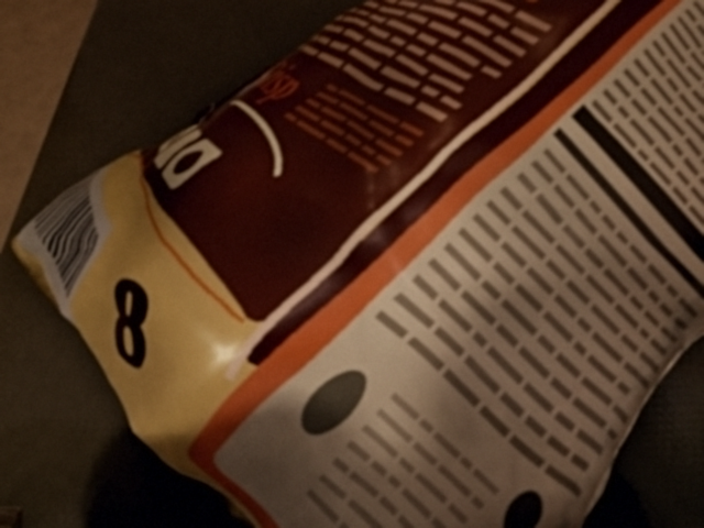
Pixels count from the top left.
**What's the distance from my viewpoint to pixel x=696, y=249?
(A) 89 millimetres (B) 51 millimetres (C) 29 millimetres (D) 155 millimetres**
A

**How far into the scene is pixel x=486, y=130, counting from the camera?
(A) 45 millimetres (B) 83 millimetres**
B

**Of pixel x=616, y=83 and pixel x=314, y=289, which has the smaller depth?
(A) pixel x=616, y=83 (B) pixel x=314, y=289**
B

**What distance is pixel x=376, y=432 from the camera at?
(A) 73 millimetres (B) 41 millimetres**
A

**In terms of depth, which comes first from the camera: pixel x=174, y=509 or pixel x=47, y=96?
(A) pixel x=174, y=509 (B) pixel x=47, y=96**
A

